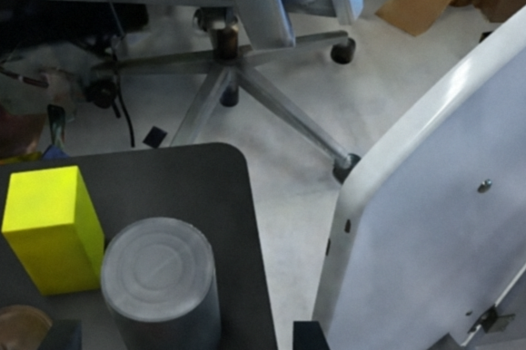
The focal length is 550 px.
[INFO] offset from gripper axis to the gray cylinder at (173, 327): left by 0.6 centimeters, down by 1.3 centimeters
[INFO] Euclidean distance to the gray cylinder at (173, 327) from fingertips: 4.0 centimeters
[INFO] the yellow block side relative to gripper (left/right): left
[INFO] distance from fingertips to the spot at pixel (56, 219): 9.0 centimeters
